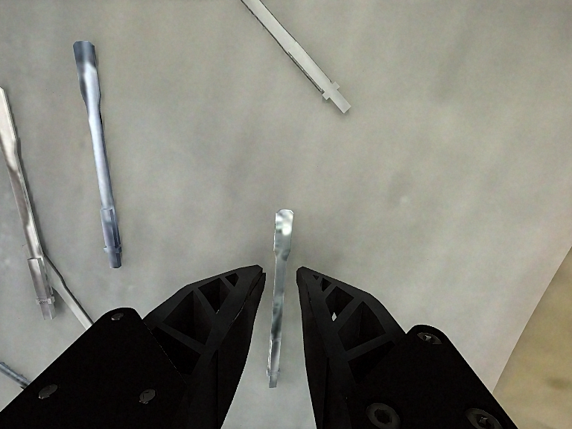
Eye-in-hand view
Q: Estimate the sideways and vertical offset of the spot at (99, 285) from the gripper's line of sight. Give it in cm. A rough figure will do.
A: Left 9 centimetres, down 1 centimetre
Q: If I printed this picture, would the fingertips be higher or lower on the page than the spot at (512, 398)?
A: Higher
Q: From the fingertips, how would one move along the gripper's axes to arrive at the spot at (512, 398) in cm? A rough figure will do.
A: Right 12 centimetres, down 8 centimetres, forward 1 centimetre
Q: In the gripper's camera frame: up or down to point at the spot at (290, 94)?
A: Up
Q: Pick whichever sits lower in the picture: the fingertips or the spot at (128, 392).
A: The spot at (128, 392)
